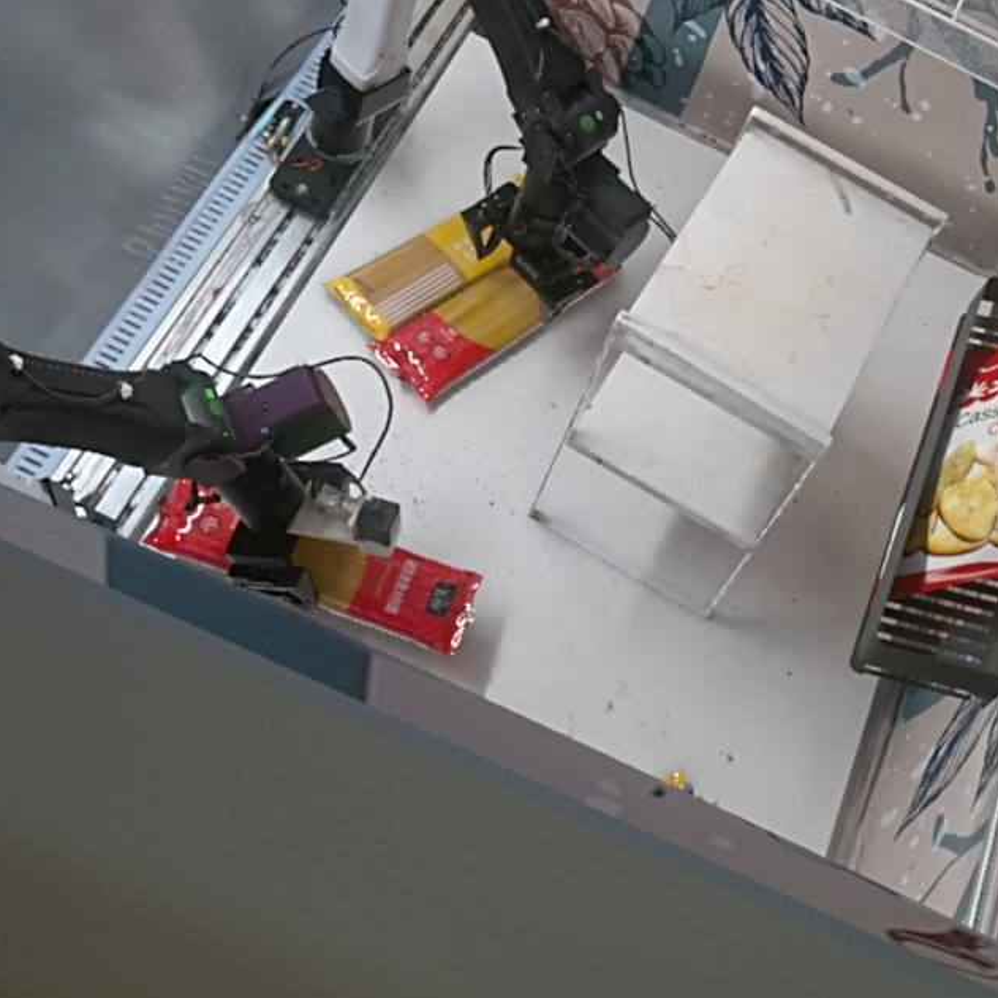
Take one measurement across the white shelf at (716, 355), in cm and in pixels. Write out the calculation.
Actual span: about 19.5 cm
Opposite edges: (632, 307), (835, 422)
Apparent span = sqrt((835 - 632)^2 + (422 - 307)^2) = 233 px
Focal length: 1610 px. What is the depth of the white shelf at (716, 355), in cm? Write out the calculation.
Depth = focal length * actual span / apparent span = 1610 * 19.5 / 233 = 134.7 cm
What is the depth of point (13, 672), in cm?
53.4
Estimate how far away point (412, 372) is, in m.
1.625
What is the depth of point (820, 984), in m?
0.507
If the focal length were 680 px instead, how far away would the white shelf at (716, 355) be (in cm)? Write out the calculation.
Depth = focal length * actual span / apparent span = 680 * 19.5 / 233 = 56.9 cm
